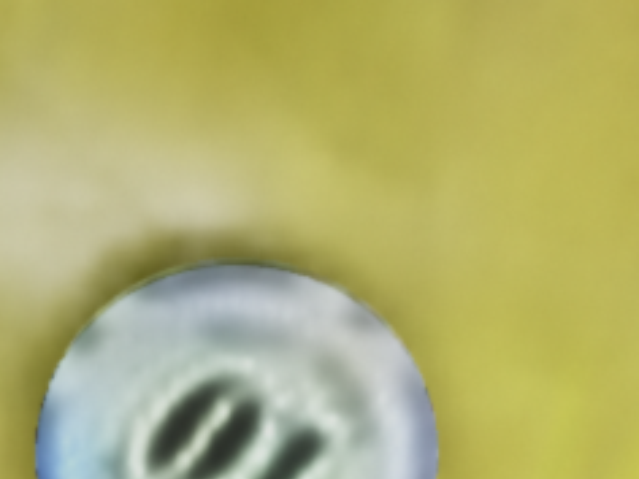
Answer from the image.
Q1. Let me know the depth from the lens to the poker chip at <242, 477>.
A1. 4.7 in

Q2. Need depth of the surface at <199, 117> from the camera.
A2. 4.5 in

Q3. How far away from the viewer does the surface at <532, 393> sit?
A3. 4.8 in

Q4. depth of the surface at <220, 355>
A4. 4.6 in

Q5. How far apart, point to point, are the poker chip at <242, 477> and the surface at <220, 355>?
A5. 0.5 in

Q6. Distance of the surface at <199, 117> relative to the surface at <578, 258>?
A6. 1.6 in

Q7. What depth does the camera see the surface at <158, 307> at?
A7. 4.5 in

